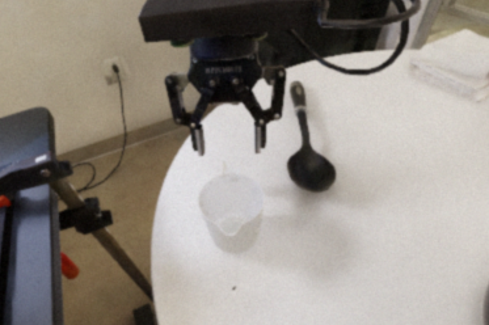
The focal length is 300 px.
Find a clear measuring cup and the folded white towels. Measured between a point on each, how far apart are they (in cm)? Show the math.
Clear measuring cup: at (228, 210), depth: about 44.1 cm
Folded white towels: at (477, 58), depth: about 56.5 cm
Difference in the image plane: about 55.4 cm
Depth difference = 56.5 - 44.1 = 12.4 cm
Straight-line distance = sqrt(difference in the image plane^2 + depth difference^2) = sqrt(55.4^2 + 12.4^2) = 56.8 cm
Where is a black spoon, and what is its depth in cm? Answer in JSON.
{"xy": [306, 160], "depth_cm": 49.3}
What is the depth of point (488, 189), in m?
0.43
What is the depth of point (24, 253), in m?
0.28
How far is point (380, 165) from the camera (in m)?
0.48
